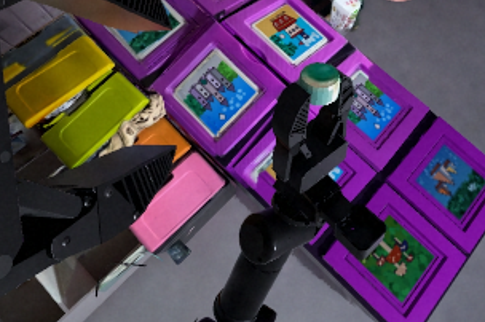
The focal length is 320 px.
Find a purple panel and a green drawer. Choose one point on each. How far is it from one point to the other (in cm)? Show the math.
Purple panel: at (391, 282), depth ≈ 101.4 cm
Green drawer: at (98, 117), depth ≈ 102.2 cm
Difference across the image ≈ 107.4 cm
Depth difference = 102.2 - 101.4 = 0.8 cm
Straight-line distance = √(difference across the image² + depth difference²) = √(107.4² + 0.8²) = 107.4 cm
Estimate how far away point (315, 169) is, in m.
0.368
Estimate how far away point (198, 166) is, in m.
1.099
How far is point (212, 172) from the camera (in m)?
1.094
